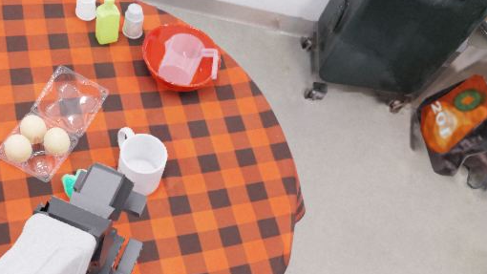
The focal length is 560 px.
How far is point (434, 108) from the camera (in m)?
2.29
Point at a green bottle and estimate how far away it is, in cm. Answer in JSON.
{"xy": [111, 27], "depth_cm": 114.9}
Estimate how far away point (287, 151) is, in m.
1.20
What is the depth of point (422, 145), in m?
2.31
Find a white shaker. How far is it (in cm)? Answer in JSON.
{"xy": [84, 13], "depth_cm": 118.4}
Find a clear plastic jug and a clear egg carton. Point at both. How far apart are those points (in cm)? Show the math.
Clear plastic jug: pixel (176, 65), depth ≈ 112.4 cm
Clear egg carton: pixel (75, 105), depth ≈ 109.2 cm
Difference across the image ≈ 21.0 cm
Depth difference = 112.4 − 109.2 = 3.2 cm
Distance = √(difference across the image² + depth difference²) = √(21.0² + 3.2²) = 21.2 cm
